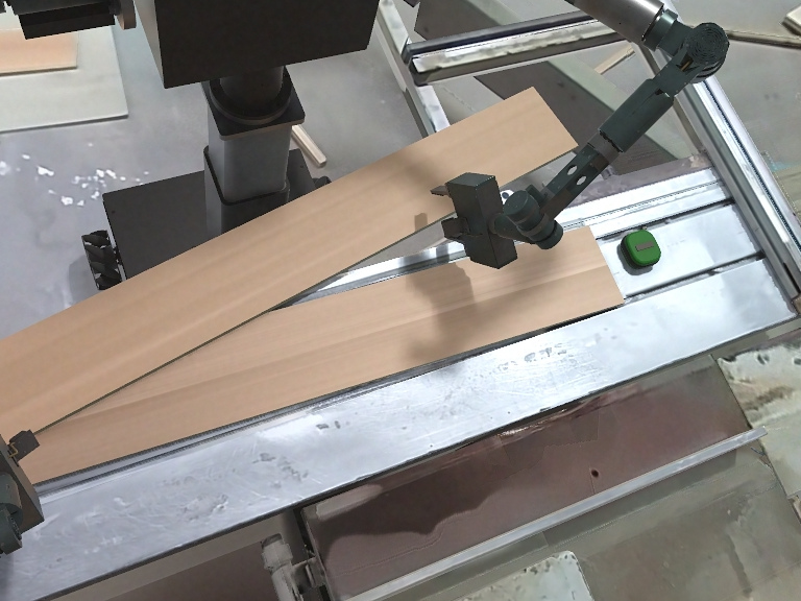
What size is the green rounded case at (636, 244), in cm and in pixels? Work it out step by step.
Real span ~ 7.4 cm
Endpoints: (631, 232), (648, 267)
Apparent span = sqrt((648 - 631)**2 + (267 - 232)**2) = 39 px
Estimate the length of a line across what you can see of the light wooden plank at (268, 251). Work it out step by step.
Real span ~ 16.2 cm
Endpoints: (252, 220), (293, 298)
Apparent span = sqrt((293 - 252)**2 + (298 - 220)**2) = 88 px
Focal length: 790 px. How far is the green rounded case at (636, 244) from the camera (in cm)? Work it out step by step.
Distance from the camera = focal length * real span / apparent span = 790 * 7.4 / 39 = 149.9 cm
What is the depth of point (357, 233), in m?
1.44
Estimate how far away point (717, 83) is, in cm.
169.9
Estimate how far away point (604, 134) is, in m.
1.16
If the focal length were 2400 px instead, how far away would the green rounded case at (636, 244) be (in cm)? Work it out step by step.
Distance from the camera = focal length * real span / apparent span = 2400 * 7.4 / 39 = 455.4 cm
